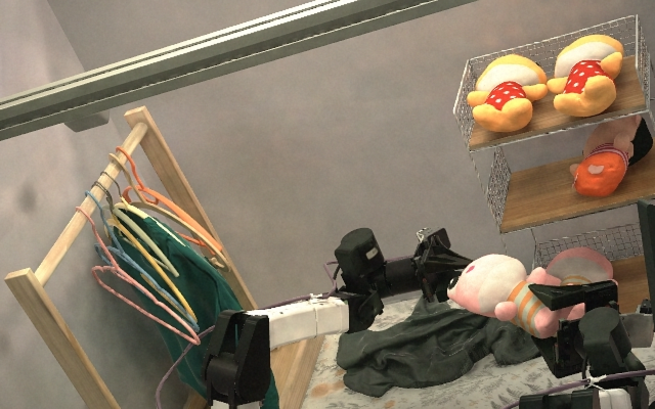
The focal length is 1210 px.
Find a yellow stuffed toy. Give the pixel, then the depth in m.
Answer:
[517, 81], 1.985 m

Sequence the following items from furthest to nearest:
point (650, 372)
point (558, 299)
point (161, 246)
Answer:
point (161, 246) > point (558, 299) > point (650, 372)

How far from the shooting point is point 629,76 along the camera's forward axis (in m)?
1.98

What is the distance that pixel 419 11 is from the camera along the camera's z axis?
956 millimetres

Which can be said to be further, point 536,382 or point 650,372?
point 536,382

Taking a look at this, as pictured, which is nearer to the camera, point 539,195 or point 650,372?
point 650,372

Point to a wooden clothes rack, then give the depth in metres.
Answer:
(69, 352), 1.862 metres

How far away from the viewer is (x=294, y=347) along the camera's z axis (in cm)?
245.7

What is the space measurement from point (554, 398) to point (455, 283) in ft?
1.49

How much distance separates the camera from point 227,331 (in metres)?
1.84

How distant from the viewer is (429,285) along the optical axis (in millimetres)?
1941

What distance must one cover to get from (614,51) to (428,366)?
0.67m

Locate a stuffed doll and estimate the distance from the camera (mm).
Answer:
(592, 179), 1981 mm

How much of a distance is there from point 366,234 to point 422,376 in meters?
0.36

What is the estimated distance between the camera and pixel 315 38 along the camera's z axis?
98.8cm

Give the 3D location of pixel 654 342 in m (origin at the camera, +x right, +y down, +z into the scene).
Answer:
(0.556, 0.234, 2.051)

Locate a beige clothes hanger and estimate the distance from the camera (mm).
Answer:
[153, 207], 2125 mm

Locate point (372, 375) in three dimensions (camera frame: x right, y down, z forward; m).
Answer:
(0.083, 0.321, 2.258)

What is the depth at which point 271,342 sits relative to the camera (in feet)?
5.96

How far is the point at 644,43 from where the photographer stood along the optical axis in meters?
2.01

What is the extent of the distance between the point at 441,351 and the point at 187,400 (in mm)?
521
